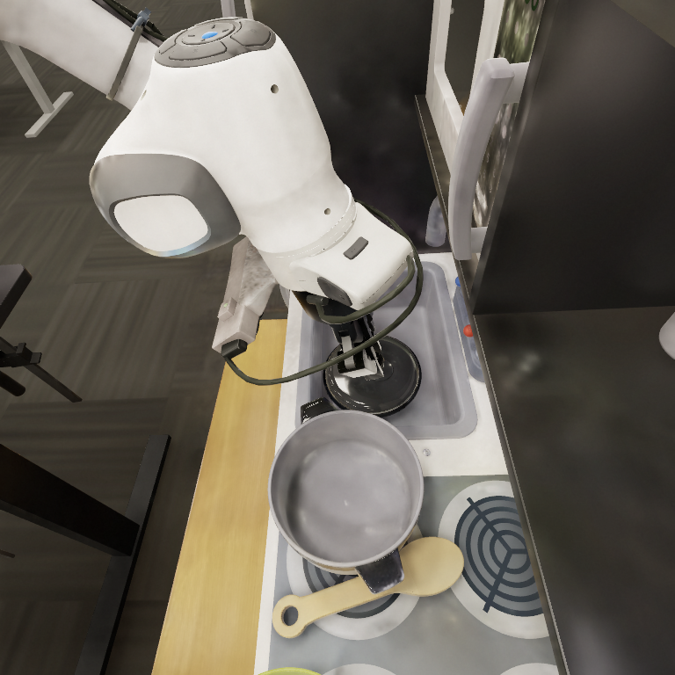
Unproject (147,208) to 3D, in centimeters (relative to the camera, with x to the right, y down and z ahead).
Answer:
(-12.9, -8.7, 28.5)

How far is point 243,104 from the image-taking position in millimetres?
237

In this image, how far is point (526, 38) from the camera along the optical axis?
0.588 feet

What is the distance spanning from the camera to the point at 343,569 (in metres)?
0.303

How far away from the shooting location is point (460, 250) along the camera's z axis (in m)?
0.223

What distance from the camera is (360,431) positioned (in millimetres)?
393

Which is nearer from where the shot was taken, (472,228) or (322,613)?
(472,228)

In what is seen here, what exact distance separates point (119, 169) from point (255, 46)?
11.8 cm

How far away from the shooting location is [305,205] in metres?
0.292

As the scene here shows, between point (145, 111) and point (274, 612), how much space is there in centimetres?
36.5

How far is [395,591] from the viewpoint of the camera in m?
0.330

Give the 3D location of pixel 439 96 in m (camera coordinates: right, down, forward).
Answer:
(0.085, -0.203, 0.354)

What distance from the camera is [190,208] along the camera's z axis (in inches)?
11.04

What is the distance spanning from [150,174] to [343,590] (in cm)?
33.4

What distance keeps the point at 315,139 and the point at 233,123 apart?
5.5cm

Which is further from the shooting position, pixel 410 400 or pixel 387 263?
pixel 410 400

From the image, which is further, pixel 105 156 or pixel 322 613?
pixel 322 613

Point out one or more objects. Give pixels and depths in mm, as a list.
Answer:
- pot (342,526): 368 mm
- wooden utensil (422,579): 333 mm
